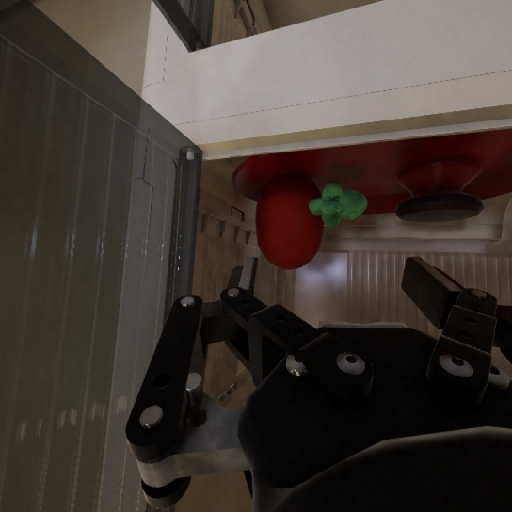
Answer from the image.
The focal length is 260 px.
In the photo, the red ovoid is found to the left of the gripper.
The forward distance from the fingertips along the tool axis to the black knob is 7 centimeters.
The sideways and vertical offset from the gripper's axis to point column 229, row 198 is 8 centimeters left and 2 centimeters up.
